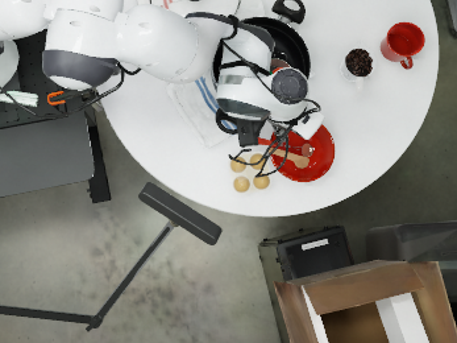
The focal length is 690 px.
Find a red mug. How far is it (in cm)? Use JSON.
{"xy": [407, 33], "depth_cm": 176.0}
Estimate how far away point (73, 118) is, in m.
1.589
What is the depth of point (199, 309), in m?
2.341
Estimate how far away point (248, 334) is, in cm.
231.9
